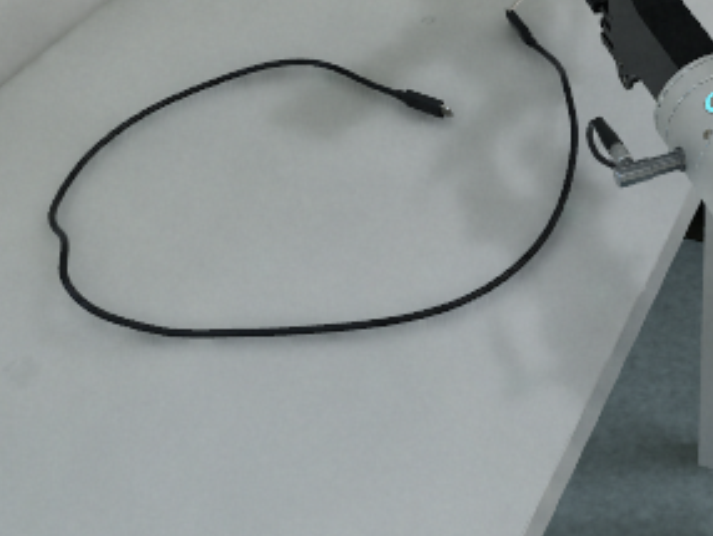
Prompt: Could you check which is nearer to the camera, the black data cable at (410, 98) or the spot at pixel (73, 492)?
Response: The spot at pixel (73, 492).

Prompt: How far back is the spot at pixel (494, 105) relative to the spot at pixel (287, 330), as seen by the camera, in centimeters? No need to be exact.
Response: 13 cm.

Prompt: 86 cm: is the spot at pixel (168, 380) farther than that from the camera? Reply YES or NO.
Response: NO.

Prompt: Find the distance between the spot at pixel (163, 43) and the camera. In centimeters, please. No need to be exact.
Response: 94 cm.

Prompt: Which of these is closer to the viewer: the spot at pixel (245, 48) or the spot at pixel (56, 327)?
Response: The spot at pixel (56, 327).

Prompt: The spot at pixel (168, 380) is how far from the black data cable at (410, 98), in centimeters? No need to be exact.
Response: 25 cm.

